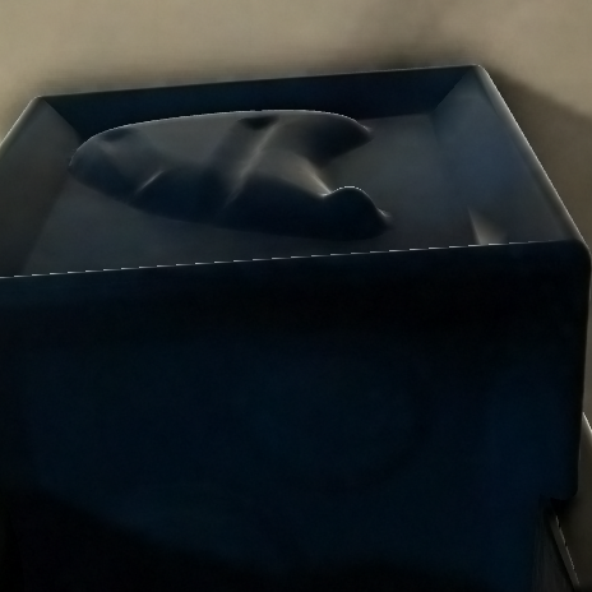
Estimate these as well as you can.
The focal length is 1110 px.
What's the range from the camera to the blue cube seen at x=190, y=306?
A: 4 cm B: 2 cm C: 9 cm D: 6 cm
C
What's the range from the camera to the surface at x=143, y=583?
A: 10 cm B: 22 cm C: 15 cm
A
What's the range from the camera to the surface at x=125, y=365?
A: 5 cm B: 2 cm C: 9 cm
C
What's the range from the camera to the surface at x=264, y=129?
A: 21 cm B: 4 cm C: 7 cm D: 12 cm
D
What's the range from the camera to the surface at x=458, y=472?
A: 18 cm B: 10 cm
B
